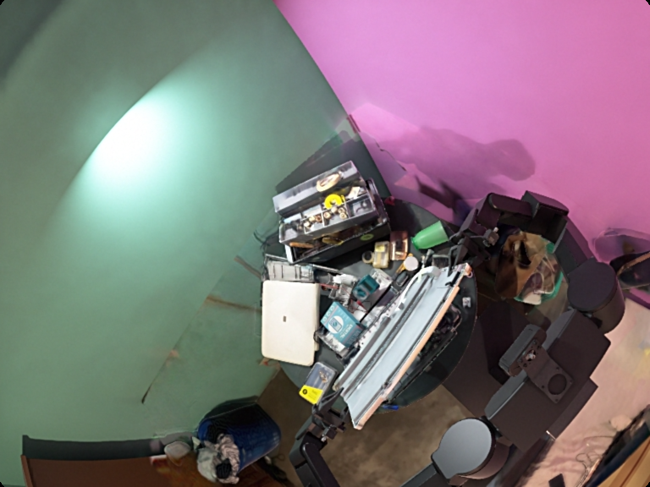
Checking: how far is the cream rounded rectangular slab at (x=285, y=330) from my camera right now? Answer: 1.127 meters
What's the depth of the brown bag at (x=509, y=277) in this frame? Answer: 1.102 meters
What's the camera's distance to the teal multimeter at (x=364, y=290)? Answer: 0.999 meters
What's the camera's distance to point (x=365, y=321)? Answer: 1.033 meters
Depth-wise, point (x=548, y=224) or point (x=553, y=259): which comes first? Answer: point (x=548, y=224)
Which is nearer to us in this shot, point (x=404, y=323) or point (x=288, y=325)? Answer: point (x=404, y=323)
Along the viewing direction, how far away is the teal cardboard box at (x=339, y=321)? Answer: 1.023 meters
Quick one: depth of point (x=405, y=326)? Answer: 0.640 meters
